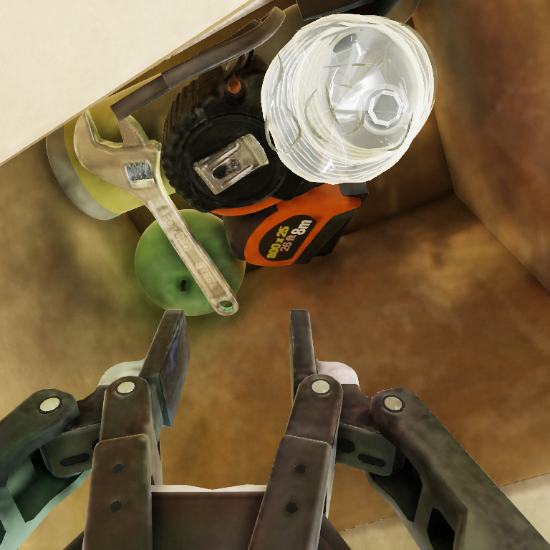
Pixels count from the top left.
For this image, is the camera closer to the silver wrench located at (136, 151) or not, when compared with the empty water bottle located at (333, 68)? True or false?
False.
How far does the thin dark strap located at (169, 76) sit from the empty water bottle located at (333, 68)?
About 2.5 in.
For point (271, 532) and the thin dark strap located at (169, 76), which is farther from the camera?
The thin dark strap located at (169, 76).
